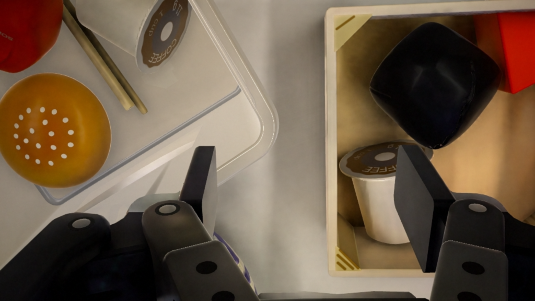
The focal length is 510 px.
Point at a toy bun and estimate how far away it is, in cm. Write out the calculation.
Pixel: (50, 113)
Opposite edges: (55, 73), (55, 188)
Apparent size = 188 − 73 = 115 px
Real size ≈ 7.0 cm
Distance = focal length × real size ÷ apparent size = 510 × 7.0 ÷ 115 = 31.0 cm
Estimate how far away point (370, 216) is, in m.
0.278
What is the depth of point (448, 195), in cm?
12.7
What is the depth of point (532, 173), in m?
0.294
